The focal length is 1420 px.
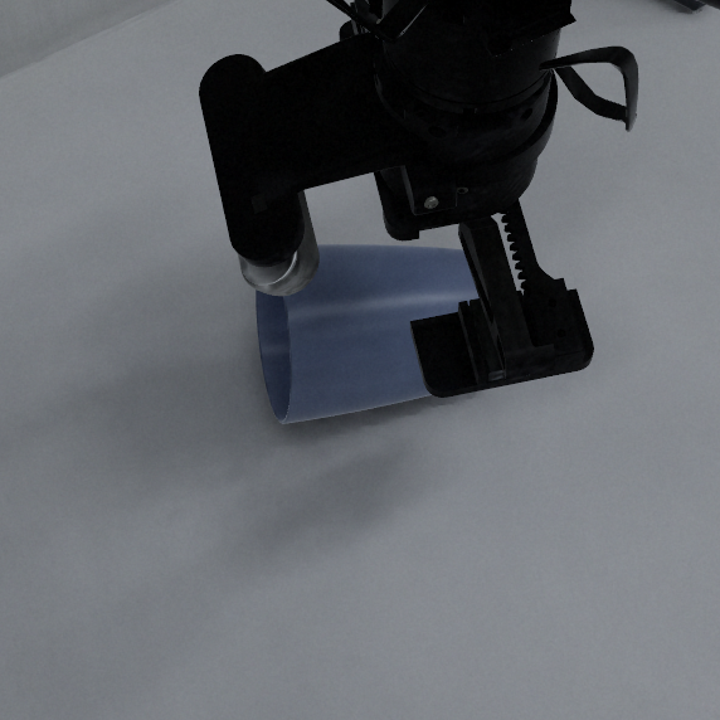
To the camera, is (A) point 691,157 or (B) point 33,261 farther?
(A) point 691,157

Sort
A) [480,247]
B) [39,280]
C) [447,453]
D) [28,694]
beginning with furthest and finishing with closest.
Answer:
[39,280] → [447,453] → [28,694] → [480,247]

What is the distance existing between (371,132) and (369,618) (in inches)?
8.06

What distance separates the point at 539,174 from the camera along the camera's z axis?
0.761 meters

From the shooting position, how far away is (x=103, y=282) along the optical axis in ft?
2.321

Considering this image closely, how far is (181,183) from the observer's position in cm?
76.1

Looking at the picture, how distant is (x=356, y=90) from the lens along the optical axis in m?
0.470

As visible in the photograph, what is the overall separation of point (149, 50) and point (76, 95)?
57 millimetres

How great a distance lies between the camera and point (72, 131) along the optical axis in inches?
31.28

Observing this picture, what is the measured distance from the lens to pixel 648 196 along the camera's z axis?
0.747 meters

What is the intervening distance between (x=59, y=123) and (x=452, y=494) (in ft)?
1.110

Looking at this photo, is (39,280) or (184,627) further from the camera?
(39,280)

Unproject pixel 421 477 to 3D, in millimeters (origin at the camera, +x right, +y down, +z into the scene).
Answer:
(27, 51, 616)

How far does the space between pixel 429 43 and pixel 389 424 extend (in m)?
0.249

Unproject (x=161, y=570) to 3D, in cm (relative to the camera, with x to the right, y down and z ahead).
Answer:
(-8.1, 8.7, 58.4)

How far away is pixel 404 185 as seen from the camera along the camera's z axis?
0.481 meters

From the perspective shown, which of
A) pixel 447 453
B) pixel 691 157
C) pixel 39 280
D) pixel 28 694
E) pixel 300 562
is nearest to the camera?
pixel 28 694

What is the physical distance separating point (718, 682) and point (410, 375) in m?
0.178

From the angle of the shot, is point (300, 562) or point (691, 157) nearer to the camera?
point (300, 562)

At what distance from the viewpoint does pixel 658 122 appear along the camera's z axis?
79.2 cm

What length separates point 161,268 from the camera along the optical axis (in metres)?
0.714

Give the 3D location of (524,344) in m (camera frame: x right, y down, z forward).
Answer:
(0.056, -0.005, 0.480)

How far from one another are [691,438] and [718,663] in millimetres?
117
